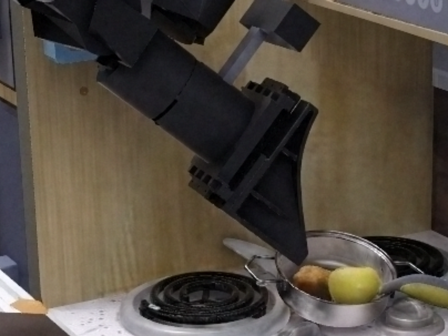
**Question:** the depth at the stove knob @ (404, 309)? I need it in metres. Round it.
**Answer:** 1.2

